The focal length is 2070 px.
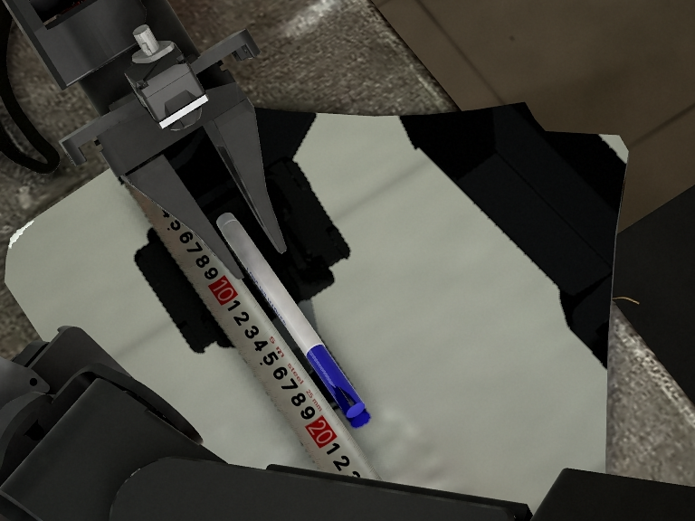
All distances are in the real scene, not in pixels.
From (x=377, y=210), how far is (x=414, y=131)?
48 mm

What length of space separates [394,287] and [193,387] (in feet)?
0.354

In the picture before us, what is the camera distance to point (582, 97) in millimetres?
1961

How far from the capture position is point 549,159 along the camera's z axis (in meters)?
1.016

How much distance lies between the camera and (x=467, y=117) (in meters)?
1.040

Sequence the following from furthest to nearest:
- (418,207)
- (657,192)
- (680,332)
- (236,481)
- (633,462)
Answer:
1. (657,192)
2. (680,332)
3. (418,207)
4. (633,462)
5. (236,481)

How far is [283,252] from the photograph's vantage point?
3.360 feet

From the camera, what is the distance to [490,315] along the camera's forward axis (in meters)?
0.979

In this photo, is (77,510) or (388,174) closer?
(77,510)

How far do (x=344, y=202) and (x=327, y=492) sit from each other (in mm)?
327

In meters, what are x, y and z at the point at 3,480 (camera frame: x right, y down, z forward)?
(-0.136, 0.087, 0.820)

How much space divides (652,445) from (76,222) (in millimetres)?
323

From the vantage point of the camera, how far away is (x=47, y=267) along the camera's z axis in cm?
105.3

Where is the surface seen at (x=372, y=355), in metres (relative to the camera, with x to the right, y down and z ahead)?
(0.012, 0.045, 0.983)

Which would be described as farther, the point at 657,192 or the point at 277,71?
the point at 657,192

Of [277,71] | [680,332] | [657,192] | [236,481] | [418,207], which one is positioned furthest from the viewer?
[657,192]

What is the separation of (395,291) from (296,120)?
11.9 centimetres

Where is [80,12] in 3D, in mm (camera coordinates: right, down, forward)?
(-123, -114, 954)

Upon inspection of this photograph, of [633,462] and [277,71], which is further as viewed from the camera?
[277,71]

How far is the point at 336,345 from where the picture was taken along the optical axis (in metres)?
0.990

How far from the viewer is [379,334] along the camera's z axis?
988 millimetres

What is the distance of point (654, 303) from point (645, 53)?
48.7 centimetres

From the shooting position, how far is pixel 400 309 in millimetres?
992
